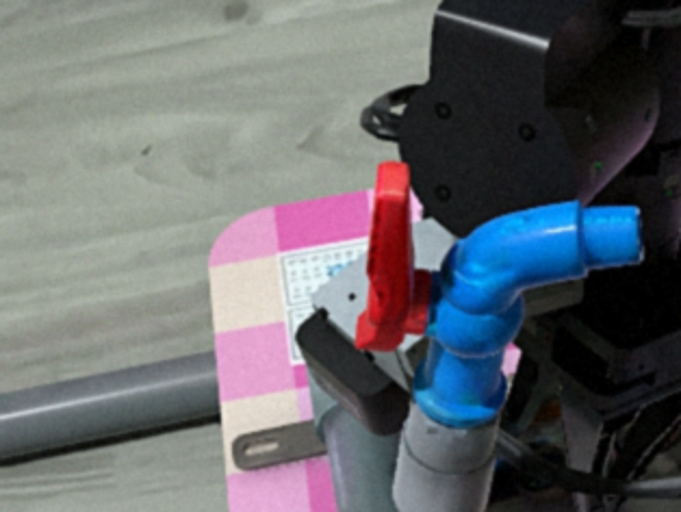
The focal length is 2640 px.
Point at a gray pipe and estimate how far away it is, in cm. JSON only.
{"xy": [50, 406], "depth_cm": 133.1}
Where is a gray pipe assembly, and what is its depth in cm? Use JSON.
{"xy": [423, 504], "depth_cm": 76.9}
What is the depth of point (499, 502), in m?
0.94
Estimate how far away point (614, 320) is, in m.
0.84
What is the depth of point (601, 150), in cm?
74.9
